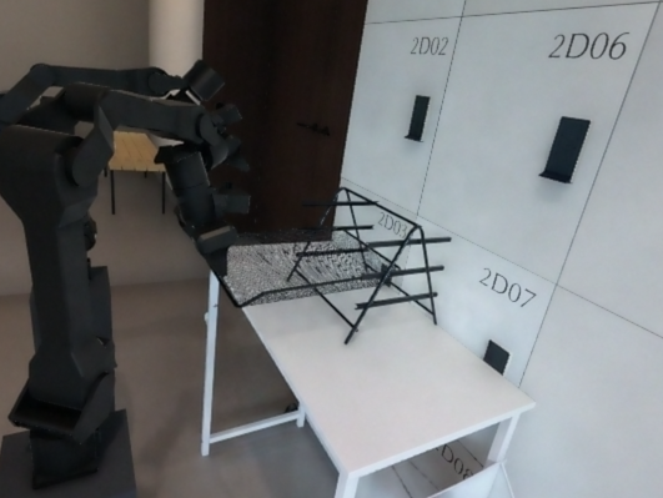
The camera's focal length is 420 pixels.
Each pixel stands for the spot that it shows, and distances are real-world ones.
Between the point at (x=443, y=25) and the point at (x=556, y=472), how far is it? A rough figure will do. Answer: around 92 cm
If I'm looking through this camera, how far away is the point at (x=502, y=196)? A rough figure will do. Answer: around 81 cm
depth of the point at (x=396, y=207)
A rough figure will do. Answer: around 109 cm
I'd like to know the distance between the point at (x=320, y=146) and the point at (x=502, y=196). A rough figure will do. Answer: around 171 cm
